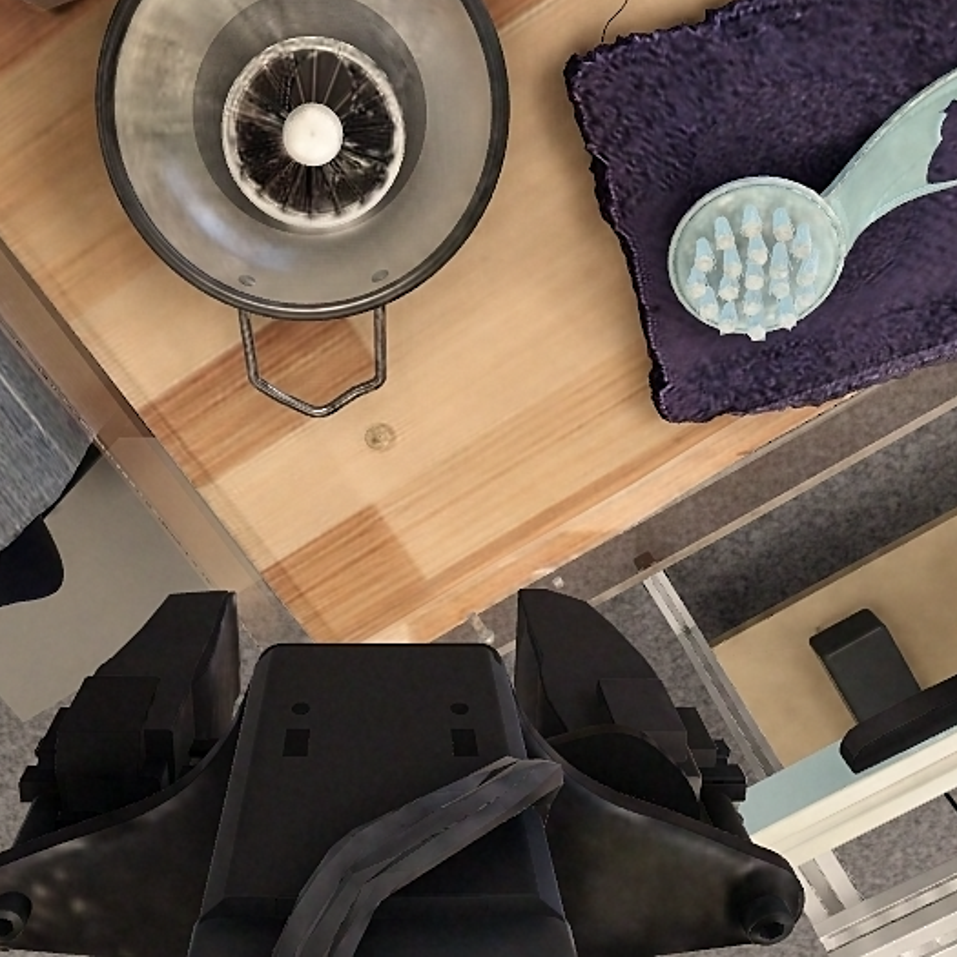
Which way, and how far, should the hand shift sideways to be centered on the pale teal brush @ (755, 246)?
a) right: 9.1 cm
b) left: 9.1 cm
a) right: 9.1 cm

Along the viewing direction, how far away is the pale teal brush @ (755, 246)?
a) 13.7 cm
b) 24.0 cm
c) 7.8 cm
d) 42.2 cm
b) 24.0 cm

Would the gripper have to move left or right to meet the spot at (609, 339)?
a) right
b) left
a) right

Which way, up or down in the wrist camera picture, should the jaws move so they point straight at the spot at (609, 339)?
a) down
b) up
b) up

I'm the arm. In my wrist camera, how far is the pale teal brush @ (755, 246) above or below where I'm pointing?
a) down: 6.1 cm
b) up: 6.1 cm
b) up: 6.1 cm

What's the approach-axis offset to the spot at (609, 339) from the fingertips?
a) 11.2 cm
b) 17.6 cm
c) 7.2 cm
a) 11.2 cm

